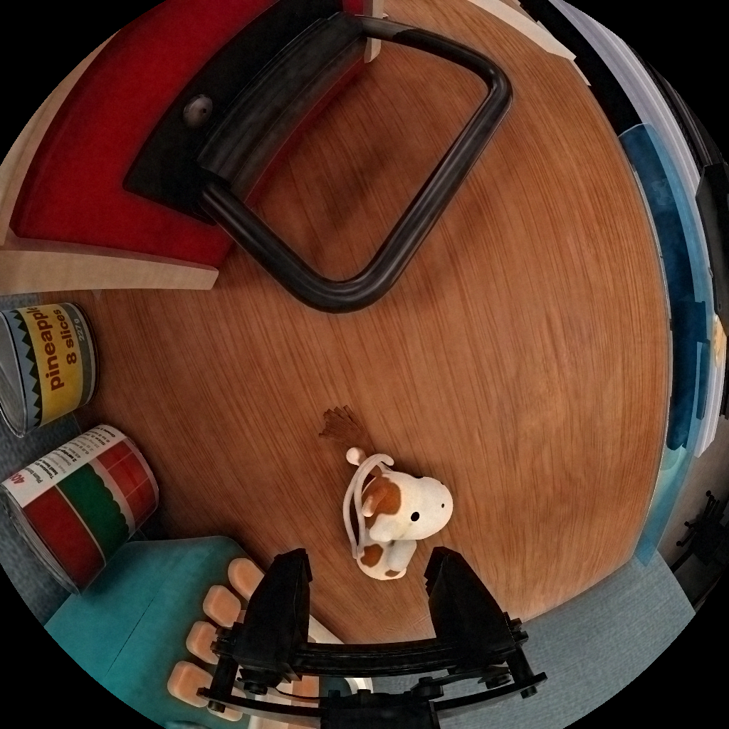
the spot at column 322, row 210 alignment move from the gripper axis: 2cm to the left and 14cm up.
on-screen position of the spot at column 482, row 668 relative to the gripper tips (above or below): Below.
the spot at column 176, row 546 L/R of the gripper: Left.
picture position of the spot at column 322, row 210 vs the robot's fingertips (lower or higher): Higher.
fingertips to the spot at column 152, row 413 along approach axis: 3cm.
